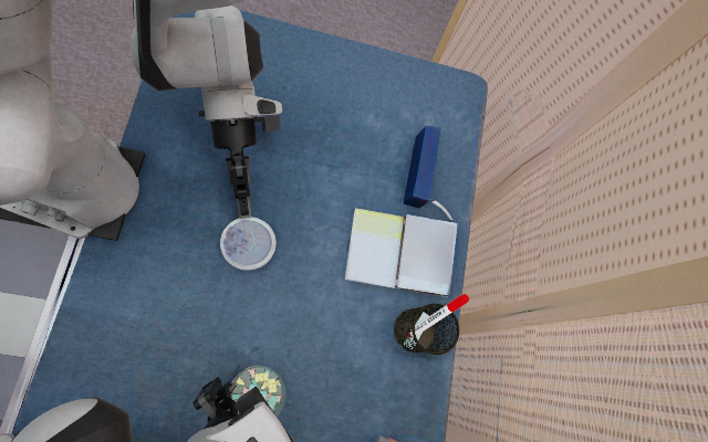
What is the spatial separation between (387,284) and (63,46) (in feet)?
5.097

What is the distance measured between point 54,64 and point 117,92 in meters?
0.235

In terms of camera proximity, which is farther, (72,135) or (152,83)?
(152,83)

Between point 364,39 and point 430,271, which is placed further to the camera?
point 364,39

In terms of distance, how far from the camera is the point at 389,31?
1.940 meters

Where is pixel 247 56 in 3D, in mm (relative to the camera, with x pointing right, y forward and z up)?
(-154, 647, 237)

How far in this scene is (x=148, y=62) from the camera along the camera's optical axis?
1.983 ft

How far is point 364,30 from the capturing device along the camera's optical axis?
1.915 meters

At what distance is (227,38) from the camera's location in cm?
63.3

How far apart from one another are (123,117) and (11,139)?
1.297 m

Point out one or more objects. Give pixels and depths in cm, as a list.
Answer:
- black mesh pen holder [402, 323]: 85.5 cm
- dark blue box [423, 185]: 88.5 cm

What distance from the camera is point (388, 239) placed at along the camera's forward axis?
891 millimetres

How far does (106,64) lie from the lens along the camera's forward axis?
1.647 m

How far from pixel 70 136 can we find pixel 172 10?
0.205m

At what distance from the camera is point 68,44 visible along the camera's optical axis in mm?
1637

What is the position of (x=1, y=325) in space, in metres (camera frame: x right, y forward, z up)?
(-0.598, 0.761, -0.177)

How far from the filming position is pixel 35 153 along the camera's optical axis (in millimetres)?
464

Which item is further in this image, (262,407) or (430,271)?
(430,271)
